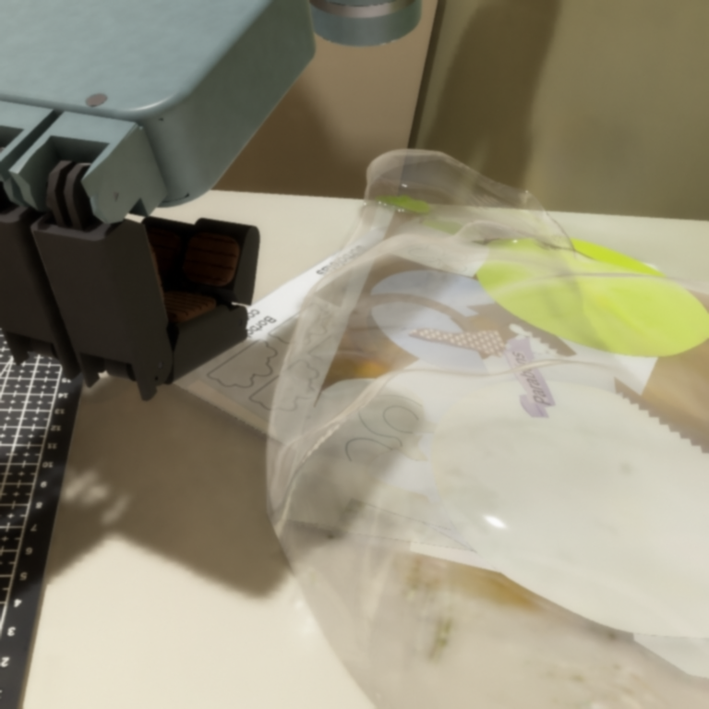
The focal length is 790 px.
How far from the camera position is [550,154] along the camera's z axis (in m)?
0.97

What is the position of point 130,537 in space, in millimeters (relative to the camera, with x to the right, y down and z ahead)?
(-76, 62, 268)

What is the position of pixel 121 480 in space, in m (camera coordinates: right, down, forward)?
(-0.086, 0.046, 0.288)

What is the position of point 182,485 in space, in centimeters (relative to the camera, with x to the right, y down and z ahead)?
(-6.4, 4.8, 29.1)

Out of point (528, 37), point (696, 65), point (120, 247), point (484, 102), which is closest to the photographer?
point (120, 247)

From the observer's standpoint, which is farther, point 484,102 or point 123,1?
point 484,102

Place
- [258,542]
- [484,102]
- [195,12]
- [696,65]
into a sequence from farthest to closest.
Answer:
[484,102]
[696,65]
[258,542]
[195,12]

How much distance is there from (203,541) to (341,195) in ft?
3.94

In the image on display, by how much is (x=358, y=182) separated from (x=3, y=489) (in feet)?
3.94

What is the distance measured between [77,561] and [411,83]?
120.6cm

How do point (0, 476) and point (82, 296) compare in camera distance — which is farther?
point (0, 476)

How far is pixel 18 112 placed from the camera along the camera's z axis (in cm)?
19.4

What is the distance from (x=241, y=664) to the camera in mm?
236

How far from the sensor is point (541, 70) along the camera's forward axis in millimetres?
995

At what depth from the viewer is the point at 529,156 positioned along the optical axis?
3.365 feet

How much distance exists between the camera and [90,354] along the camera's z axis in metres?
0.21

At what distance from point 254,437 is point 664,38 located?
66.4 centimetres

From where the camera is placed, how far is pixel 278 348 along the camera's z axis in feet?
1.22

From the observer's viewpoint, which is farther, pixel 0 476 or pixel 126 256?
pixel 0 476

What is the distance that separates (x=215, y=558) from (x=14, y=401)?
110mm

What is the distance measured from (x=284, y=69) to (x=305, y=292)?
0.634 feet

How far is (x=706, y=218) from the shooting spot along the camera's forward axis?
71.7 centimetres

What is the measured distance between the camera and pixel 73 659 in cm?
22.8
